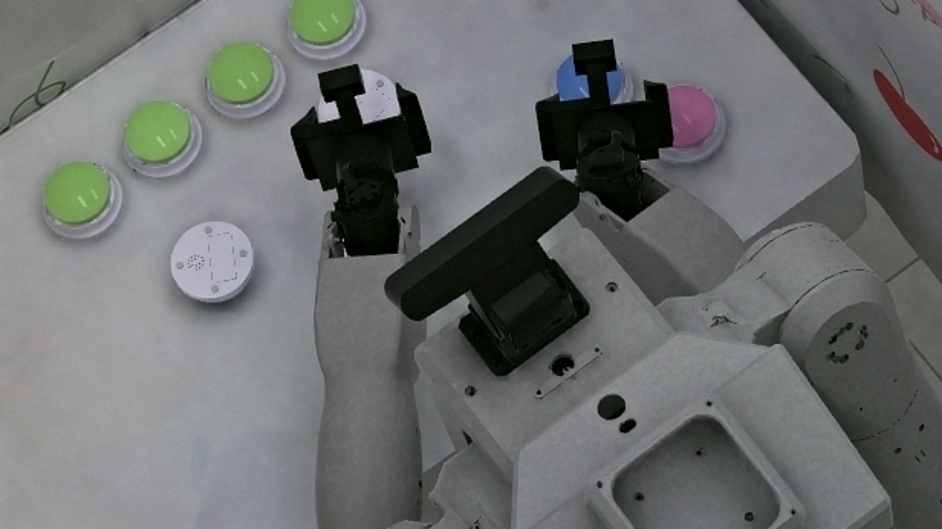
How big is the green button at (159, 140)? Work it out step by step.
Actual size ≈ 8.6 cm
Edge pixels: (122, 140), (203, 140)
Size in the image = 203 - 122 = 81 px
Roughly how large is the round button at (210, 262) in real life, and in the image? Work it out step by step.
Actual size ≈ 8.7 cm
Edge pixels: (171, 262), (253, 262)
Size in the image = 253 - 171 = 82 px
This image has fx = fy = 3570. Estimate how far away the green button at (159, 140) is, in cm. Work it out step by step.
Depth = focal length × actual size / size in the image = 3570 × 8.6 / 81 = 379.0 cm
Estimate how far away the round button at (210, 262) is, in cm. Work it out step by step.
Depth = focal length × actual size / size in the image = 3570 × 8.7 / 82 = 378.8 cm
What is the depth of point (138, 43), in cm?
389.8
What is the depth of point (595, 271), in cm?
299.7
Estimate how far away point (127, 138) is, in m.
3.81
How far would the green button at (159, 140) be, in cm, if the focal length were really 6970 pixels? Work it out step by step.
Depth = focal length × actual size / size in the image = 6970 × 8.6 / 81 = 740.0 cm
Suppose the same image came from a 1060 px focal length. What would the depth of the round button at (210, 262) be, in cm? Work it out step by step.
Depth = focal length × actual size / size in the image = 1060 × 8.7 / 82 = 112.5 cm
